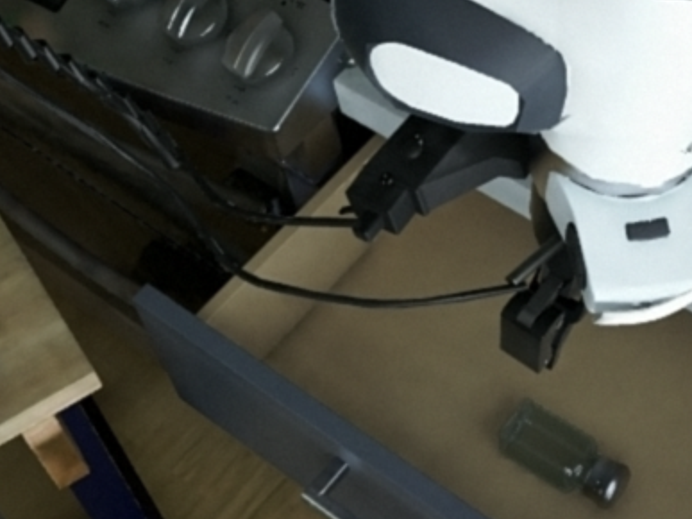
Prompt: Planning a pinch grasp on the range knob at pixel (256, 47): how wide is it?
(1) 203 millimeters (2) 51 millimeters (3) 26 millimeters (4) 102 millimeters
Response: 2

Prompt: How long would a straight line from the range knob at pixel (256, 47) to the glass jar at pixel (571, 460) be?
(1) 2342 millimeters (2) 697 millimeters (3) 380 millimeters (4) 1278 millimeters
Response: 3

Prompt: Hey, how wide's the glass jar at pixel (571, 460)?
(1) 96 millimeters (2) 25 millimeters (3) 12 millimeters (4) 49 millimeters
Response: 4

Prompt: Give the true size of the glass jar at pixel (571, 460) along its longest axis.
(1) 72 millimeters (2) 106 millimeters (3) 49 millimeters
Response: 1

